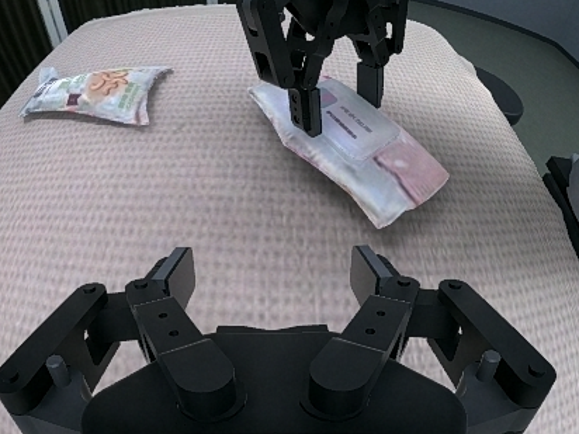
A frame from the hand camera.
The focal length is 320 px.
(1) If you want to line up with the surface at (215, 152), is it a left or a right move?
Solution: Left.
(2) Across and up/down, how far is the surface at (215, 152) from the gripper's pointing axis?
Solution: 5.0 cm to the left / 4.3 cm up.
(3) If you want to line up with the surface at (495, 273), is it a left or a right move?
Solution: Right.
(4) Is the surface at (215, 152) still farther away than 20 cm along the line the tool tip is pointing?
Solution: No.
